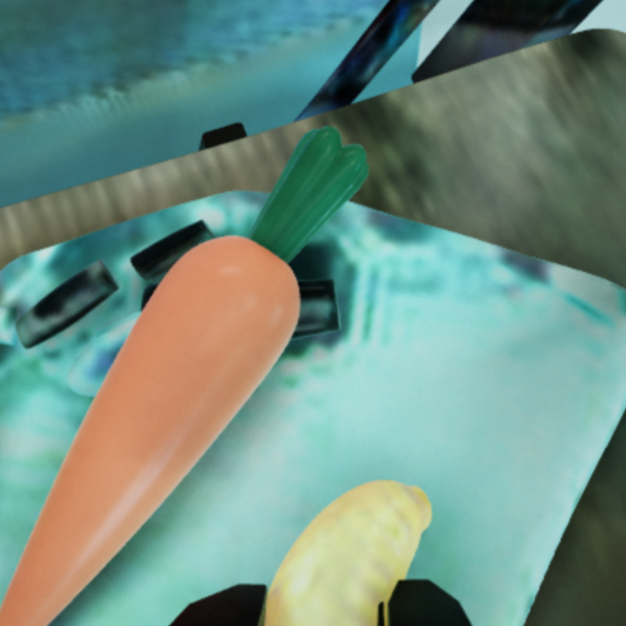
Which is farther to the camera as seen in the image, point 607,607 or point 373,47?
point 373,47

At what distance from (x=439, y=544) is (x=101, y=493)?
0.07 metres

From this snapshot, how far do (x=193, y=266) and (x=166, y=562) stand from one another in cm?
6.5

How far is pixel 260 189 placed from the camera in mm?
190

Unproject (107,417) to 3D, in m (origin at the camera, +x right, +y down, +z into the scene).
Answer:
(-0.040, 0.020, 0.137)

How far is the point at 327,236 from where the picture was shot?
160 millimetres

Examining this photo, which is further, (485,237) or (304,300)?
(485,237)

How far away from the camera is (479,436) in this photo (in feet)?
0.50

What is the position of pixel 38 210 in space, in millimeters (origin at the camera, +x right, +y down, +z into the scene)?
(-76, -29, 193)

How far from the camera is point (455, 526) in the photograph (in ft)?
0.48

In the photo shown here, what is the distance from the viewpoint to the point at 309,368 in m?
0.16

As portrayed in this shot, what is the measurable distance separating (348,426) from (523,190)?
0.09 metres

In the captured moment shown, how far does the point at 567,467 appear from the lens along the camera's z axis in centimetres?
14.6

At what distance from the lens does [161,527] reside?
0.502 feet

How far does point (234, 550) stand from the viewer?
151mm

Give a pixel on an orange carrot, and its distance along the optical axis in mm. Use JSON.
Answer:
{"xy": [199, 348], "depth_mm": 134}

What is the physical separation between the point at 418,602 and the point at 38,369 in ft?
0.34

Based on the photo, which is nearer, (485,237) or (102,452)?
(102,452)
